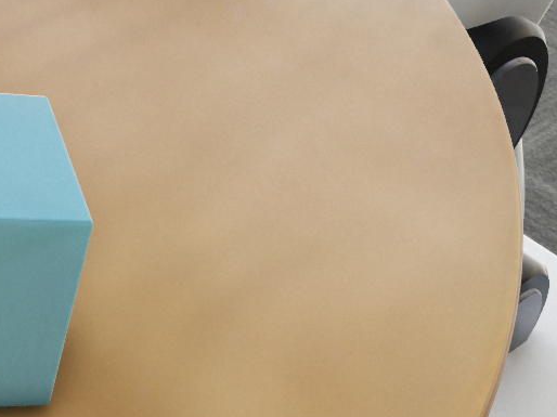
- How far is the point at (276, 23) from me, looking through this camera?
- about 29.6 cm
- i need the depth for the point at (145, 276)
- about 20.2 cm
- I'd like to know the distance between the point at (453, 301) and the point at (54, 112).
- about 7.9 cm
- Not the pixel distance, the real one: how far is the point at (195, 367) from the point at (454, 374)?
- about 4.2 cm
